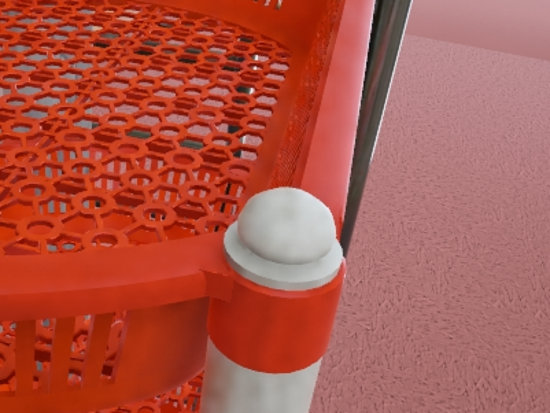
<question>Give me the depth of the spot at pixel (29, 372). I need it in cm. No need to be exact.</question>
<answer>17 centimeters.</answer>
<question>Give me the depth of the spot at pixel (78, 275). I need it in cm. No need to be exact.</question>
<answer>15 centimeters.</answer>
<question>Give me the depth of the spot at pixel (181, 362). I need it in cm. No need to be exact.</question>
<answer>20 centimeters.</answer>
<question>Give me the depth of the spot at pixel (58, 137). I need it in cm. No need to be exact.</question>
<answer>31 centimeters.</answer>
<question>Give me the depth of the spot at pixel (96, 140). I need it in cm. No need to be exact.</question>
<answer>31 centimeters.</answer>
